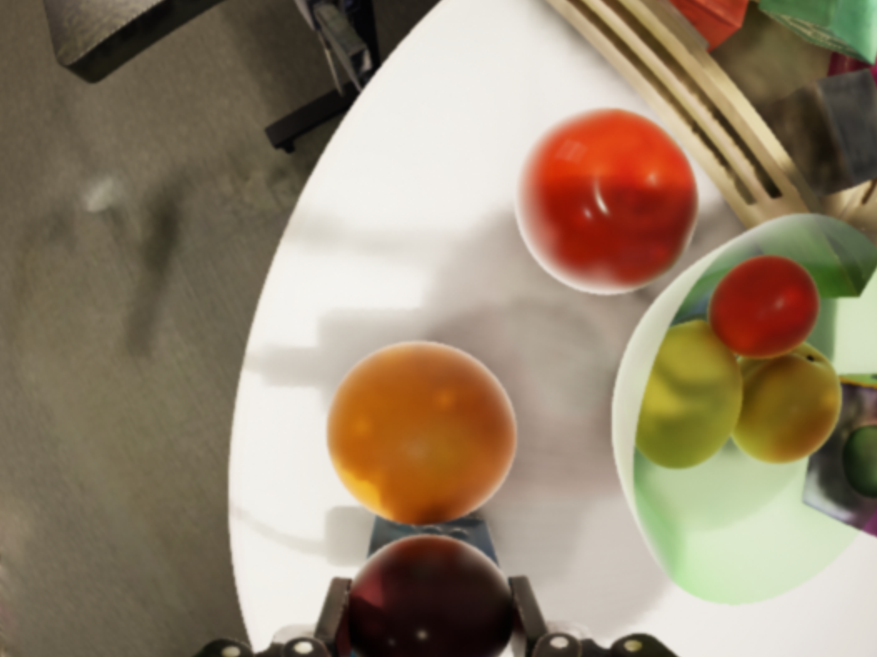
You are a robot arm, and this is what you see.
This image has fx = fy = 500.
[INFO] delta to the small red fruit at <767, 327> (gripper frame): 13 centimetres right / 9 centimetres up / 1 centimetre forward
